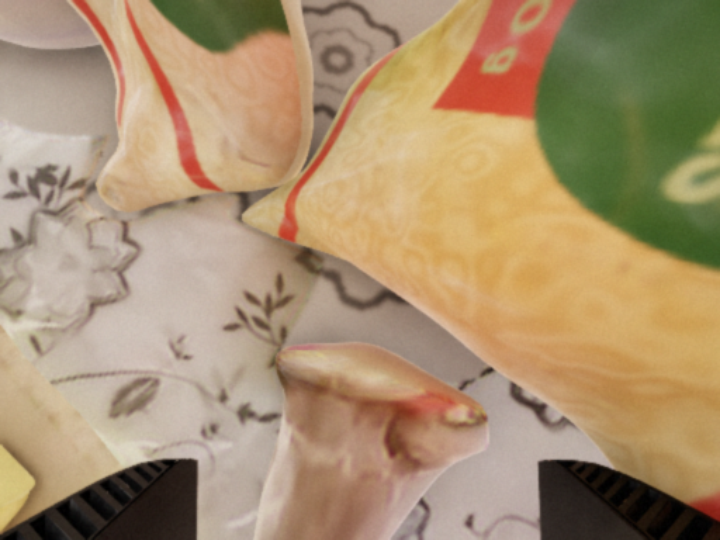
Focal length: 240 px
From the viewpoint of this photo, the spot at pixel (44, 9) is 104 millimeters away.
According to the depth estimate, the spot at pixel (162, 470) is 60 millimeters from the camera.
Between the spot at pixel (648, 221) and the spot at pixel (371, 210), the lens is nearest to the spot at pixel (648, 221).
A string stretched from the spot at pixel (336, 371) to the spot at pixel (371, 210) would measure 57 millimeters.
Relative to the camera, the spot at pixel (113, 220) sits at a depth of 117 millimeters.
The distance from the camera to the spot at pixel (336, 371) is 86 millimeters.
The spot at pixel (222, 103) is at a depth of 93 millimeters.
